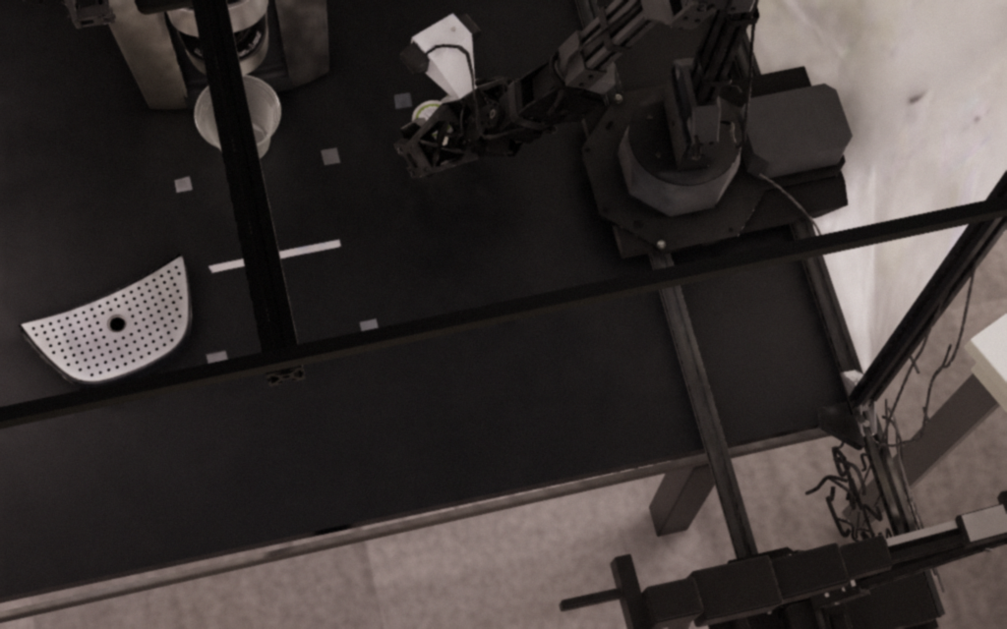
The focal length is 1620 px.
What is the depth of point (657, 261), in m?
1.80
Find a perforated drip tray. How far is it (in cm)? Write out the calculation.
Location: (72, 342)
Opposite edges: (49, 359), (188, 300)
Span in pixels = sqrt((188 - 49)^2 + (359 - 300)^2) = 151 px
True span: about 15.9 cm
Distance from the camera = focal length * true span / span in pixels = 1620 * 15.9 / 151 = 170.6 cm
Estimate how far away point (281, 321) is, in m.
0.88
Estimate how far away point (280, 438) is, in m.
1.74
